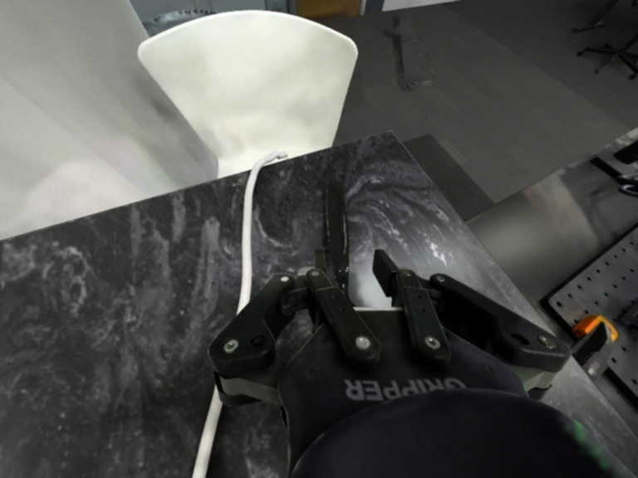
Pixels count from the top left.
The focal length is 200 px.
Query: ok so the thick white power cable at column 245, row 229 and the spot at pixel column 472, row 365, which one is further away from the camera in this shot
Result: Probably the thick white power cable at column 245, row 229.
Query: How far away from the viewer does the black spoon at column 337, row 247 sit in metres? Round it.
Result: 0.20 m, roughly.
Query: What's the camera's distance to the spot at pixel column 529, row 384 in metres? Round it.
Result: Somewhere near 0.07 m.
Query: Let me know the depth of the spot at pixel column 370, row 342. (in metres) Round it.
Result: Estimated at 0.07 m.
Query: Checking: how far is the thick white power cable at column 245, row 229 from the black spoon at column 337, row 247 in metres? Round it.
Result: I'd say 0.09 m.
Query: Report the depth value at the spot at pixel column 609, row 367. (in metres) Round it.
Result: Its depth is about 0.25 m.
